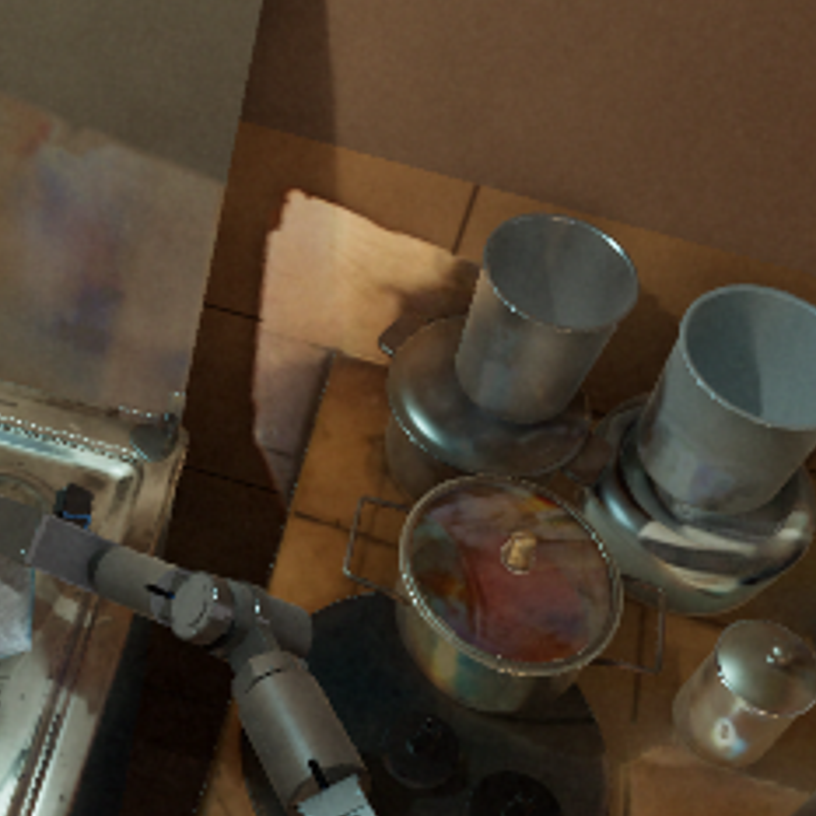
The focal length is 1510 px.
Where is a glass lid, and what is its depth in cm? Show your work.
Pixel: (520, 537)
Endpoints: (432, 494), (591, 652)
Span in the image = sqrt((591 - 432)^2 + (652 - 494)^2) = 224 px
True span ≈ 19.0 cm
Depth = focal length * true span / span in the image = 1510 * 19.0 / 224 = 128.1 cm
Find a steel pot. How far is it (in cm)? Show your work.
Pixel: (726, 365)
Endpoints: (677, 340), (805, 456)
Span in the image = sqrt((805 - 677)^2 + (456 - 340)^2) = 173 px
True span ≈ 15.0 cm
Depth = focal length * true span / span in the image = 1510 * 15.0 / 173 = 130.9 cm
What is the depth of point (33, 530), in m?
1.159
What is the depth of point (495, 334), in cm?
129.4
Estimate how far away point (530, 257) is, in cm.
135.7
